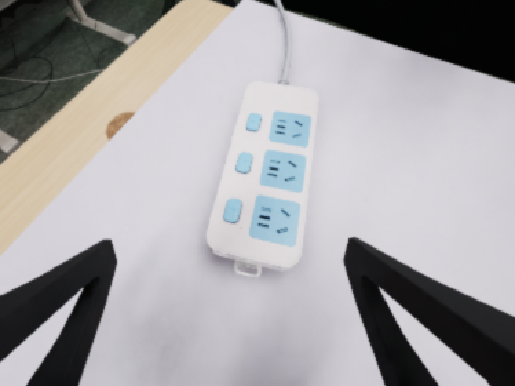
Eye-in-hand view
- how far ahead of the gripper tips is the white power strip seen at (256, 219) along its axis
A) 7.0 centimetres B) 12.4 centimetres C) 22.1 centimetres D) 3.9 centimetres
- A
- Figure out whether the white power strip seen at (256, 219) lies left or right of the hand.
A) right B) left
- A
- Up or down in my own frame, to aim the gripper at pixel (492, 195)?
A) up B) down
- B
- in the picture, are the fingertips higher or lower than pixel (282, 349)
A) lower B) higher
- B
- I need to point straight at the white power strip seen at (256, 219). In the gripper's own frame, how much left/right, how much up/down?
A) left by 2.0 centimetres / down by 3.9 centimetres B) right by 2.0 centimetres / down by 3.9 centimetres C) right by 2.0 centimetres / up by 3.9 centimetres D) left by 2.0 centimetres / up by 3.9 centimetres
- B
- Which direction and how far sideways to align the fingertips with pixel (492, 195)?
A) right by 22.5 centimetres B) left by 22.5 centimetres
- A
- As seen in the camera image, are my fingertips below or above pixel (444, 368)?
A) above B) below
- A
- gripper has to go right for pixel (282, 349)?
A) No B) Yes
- B
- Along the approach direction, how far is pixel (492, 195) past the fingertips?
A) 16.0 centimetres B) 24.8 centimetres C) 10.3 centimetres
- C
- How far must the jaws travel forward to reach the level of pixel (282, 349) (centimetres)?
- 1.9 centimetres
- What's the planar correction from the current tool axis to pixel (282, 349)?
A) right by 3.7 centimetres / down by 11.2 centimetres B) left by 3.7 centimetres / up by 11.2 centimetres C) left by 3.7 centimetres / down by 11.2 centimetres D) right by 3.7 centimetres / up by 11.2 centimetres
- A
